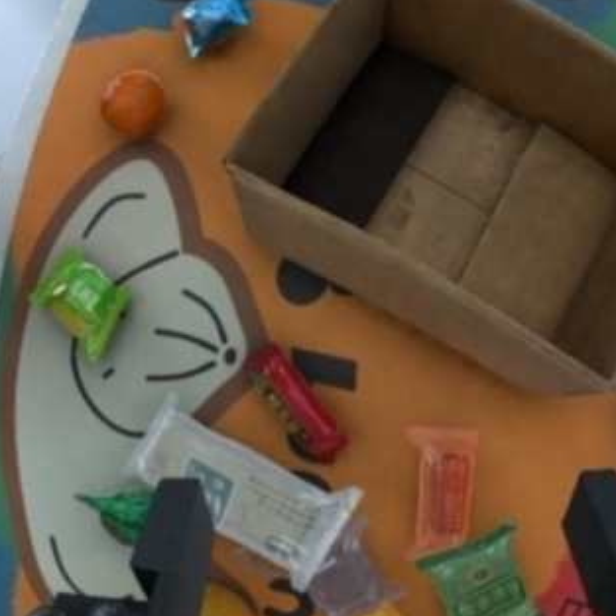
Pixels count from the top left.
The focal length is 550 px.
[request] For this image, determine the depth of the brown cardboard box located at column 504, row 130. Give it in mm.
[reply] 313
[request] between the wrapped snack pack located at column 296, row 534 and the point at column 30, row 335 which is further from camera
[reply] point at column 30, row 335
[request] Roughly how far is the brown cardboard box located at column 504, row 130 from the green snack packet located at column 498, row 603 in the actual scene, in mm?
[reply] 284
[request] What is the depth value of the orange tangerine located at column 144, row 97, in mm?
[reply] 304
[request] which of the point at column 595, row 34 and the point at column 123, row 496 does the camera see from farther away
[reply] point at column 595, row 34
